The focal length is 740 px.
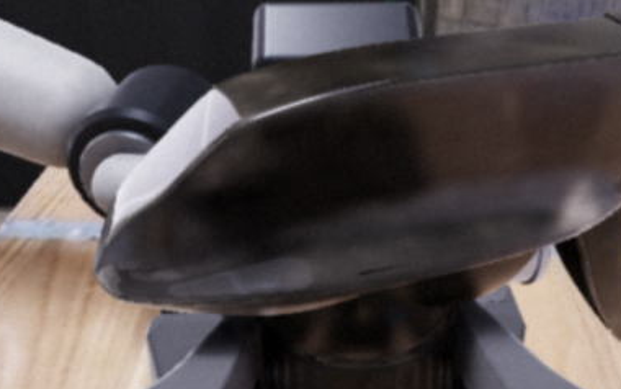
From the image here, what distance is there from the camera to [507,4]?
1752 millimetres

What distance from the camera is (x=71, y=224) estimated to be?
1.445ft

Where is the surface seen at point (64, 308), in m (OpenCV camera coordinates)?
(-0.121, 0.056, 0.376)

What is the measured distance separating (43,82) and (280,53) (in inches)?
7.40

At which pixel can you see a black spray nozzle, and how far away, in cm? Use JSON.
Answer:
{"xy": [262, 208], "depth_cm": 9.5}

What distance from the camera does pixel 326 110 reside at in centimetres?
9.1

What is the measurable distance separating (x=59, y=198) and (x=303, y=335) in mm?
392

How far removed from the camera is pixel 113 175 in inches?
12.31

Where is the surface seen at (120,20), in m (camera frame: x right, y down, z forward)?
(-0.451, -0.414, 1.776)

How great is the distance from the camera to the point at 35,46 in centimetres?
33.8

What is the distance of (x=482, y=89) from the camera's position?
0.094m

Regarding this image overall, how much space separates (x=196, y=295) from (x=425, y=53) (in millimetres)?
43

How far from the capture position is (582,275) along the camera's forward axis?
134 millimetres

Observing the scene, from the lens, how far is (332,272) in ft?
0.314

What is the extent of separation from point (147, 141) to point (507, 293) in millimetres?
173
